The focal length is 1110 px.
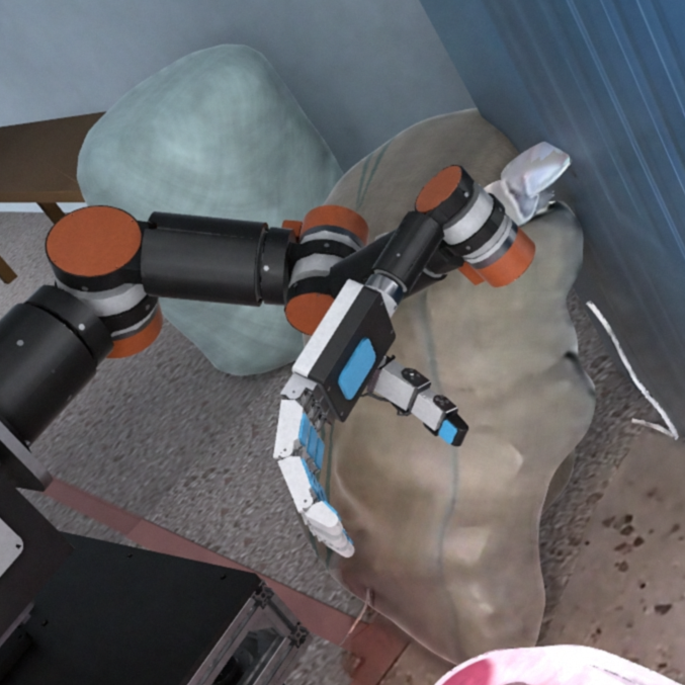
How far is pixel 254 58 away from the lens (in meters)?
2.409

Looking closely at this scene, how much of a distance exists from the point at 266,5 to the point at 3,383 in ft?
5.016

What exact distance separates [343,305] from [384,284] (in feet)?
0.199

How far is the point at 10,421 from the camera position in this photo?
133.2 cm

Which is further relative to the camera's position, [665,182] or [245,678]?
[245,678]

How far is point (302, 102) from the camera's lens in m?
2.796

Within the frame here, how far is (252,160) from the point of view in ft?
7.576

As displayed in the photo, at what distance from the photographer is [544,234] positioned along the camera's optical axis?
1421 millimetres

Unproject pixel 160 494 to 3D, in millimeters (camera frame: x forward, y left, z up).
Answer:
(2436, 398, -333)

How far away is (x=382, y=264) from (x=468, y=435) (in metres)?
0.383

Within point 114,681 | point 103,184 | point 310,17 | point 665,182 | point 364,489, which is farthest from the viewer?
point 310,17

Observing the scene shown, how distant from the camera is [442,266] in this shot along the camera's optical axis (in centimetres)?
123.1

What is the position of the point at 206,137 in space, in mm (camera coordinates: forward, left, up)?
(2263, 271, 411)

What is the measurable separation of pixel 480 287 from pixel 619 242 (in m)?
0.182

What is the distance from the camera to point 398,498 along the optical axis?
1.574 metres

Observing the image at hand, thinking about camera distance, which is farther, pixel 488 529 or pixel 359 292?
pixel 488 529

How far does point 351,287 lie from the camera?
43.70 inches

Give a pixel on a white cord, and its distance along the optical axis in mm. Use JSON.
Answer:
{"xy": [592, 306], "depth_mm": 1585}
